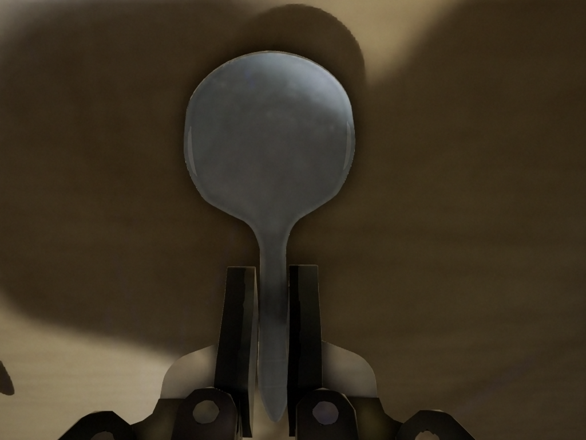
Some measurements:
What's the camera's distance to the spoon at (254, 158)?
The spoon at (254, 158) sits about 11.9 centimetres away.

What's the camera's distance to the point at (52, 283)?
The point at (52, 283) sits about 15.8 centimetres away.

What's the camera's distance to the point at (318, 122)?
The point at (318, 122) sits about 11.2 centimetres away.

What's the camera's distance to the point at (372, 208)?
The point at (372, 208) sits about 14.1 centimetres away.

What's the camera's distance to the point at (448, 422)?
The point at (448, 422) sits about 10.2 centimetres away.

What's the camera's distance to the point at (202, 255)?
The point at (202, 255) sits about 15.1 centimetres away.

